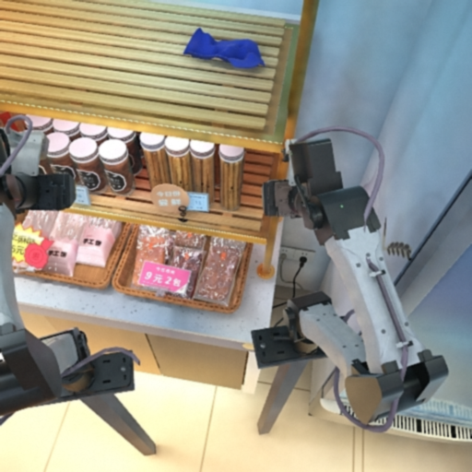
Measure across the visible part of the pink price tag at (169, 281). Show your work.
Real size ≈ 14.6 cm
Opposite edges: (139, 275), (187, 286)
Size in pixels = √((187 - 139)² + (286 - 275)²) = 49 px
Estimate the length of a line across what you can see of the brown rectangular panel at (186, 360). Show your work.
Real size ≈ 32.6 cm
Opposite edges: (155, 355), (244, 370)
Size in pixels = √((244 - 155)² + (370 - 355)²) = 90 px
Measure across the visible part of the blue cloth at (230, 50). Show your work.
Real size ≈ 15.3 cm
Opposite edges: (189, 41), (261, 57)
Size in pixels = √((261 - 189)² + (57 - 41)²) = 74 px
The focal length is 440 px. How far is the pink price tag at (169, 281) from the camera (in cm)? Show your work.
Distance = focal length × real size / size in pixels = 440 × 14.6 / 49 = 131.1 cm
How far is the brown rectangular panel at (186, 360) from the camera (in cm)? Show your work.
Distance = focal length × real size / size in pixels = 440 × 32.6 / 90 = 159.4 cm
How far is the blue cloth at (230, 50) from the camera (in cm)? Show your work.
Distance = focal length × real size / size in pixels = 440 × 15.3 / 74 = 91.0 cm
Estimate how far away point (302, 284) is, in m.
2.139
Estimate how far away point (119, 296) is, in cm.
137.7
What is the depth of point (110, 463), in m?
1.740
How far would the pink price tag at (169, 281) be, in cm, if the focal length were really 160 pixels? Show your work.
Distance = focal length × real size / size in pixels = 160 × 14.6 / 49 = 47.7 cm
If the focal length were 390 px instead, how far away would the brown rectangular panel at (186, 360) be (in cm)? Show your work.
Distance = focal length × real size / size in pixels = 390 × 32.6 / 90 = 141.3 cm
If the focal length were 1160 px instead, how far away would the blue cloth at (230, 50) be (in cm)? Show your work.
Distance = focal length × real size / size in pixels = 1160 × 15.3 / 74 = 239.8 cm
